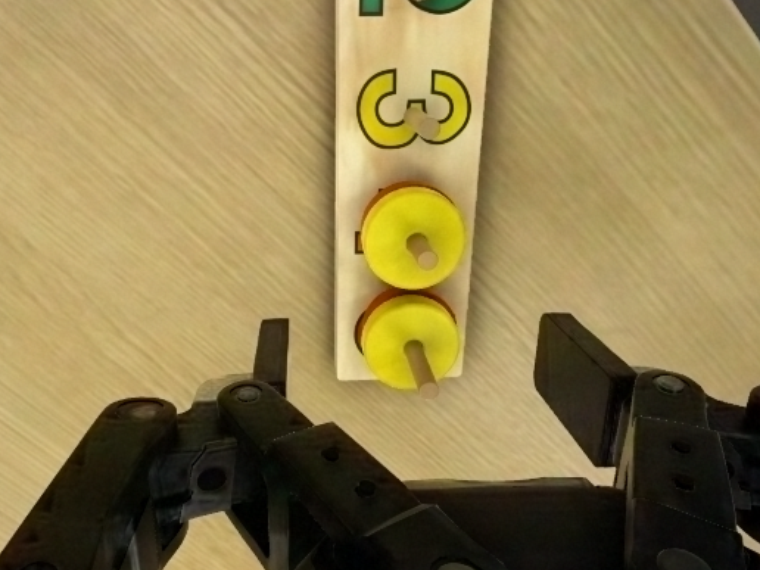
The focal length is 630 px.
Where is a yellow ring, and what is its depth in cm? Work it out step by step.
Position in the image: (433, 206)
Edge pixels: (377, 274), (449, 201)
Size in pixels = √((449 - 377)² + (274 - 201)²) = 103 px
Real size ≈ 3.6 cm
Distance from the camera = focal length × real size / size in pixels = 630 × 3.6 / 103 = 22.0 cm
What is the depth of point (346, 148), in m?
0.23
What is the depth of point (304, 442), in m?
0.10
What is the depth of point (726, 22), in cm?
23.3
